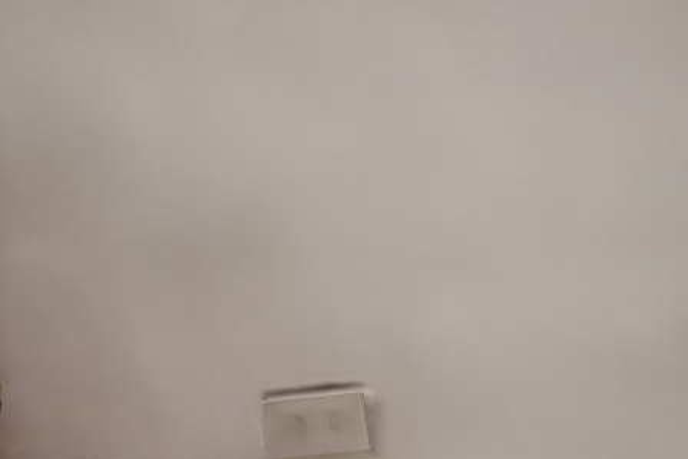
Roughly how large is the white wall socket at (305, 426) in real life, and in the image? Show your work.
Physical size ≈ 11.8 cm
Edges: (259, 431), (366, 420)
Size in pixels = √((366 - 259)² + (431 - 420)²) = 108 px
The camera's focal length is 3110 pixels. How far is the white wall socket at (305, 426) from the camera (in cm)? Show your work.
Distance = focal length · physical size / size in pixels = 3110 · 11.8 / 108 = 339.8 cm
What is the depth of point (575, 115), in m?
3.285
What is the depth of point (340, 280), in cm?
335.6
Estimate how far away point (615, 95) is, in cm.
327.7
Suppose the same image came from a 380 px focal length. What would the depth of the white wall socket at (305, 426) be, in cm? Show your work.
Distance = focal length · physical size / size in pixels = 380 · 11.8 / 108 = 41.5 cm
